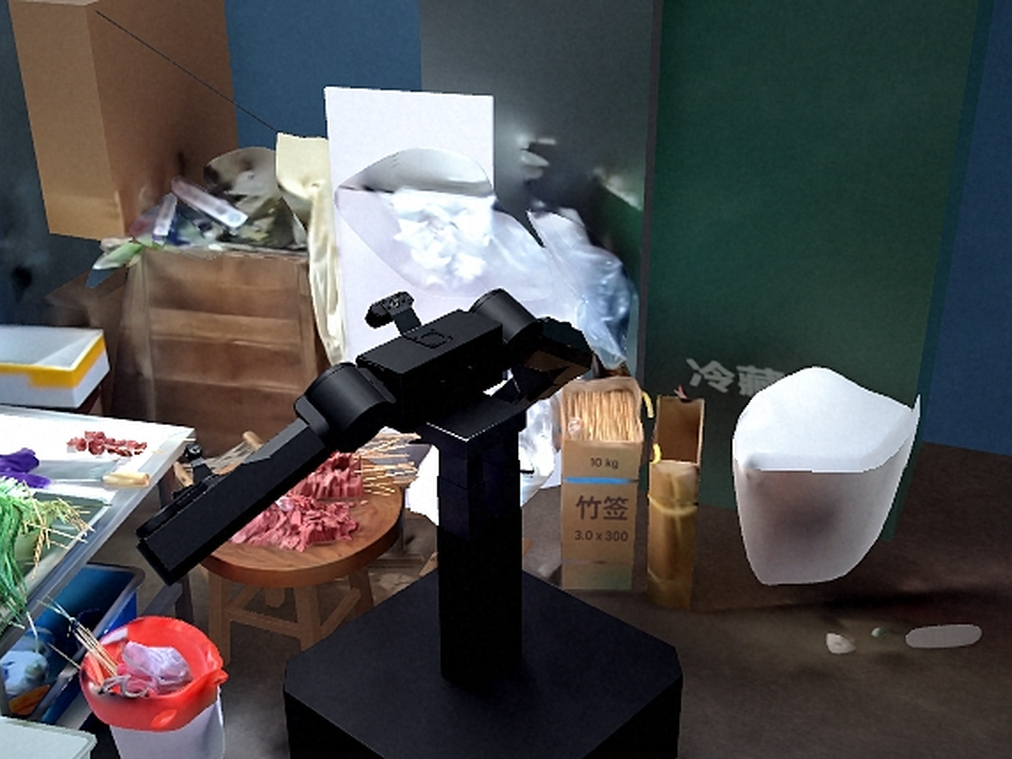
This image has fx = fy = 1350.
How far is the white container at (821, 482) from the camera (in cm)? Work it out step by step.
Physical span ≈ 51.9 cm
Opposite edges: (782, 583), (841, 375)
Apparent span = √((841 - 782)² + (583 - 375)²) = 216 px
Depth = focal length · physical span / apparent span = 1350 · 51.9 / 216 = 324.4 cm
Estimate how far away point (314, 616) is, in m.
2.868
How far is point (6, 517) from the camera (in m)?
2.530
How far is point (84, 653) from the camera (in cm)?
275.3
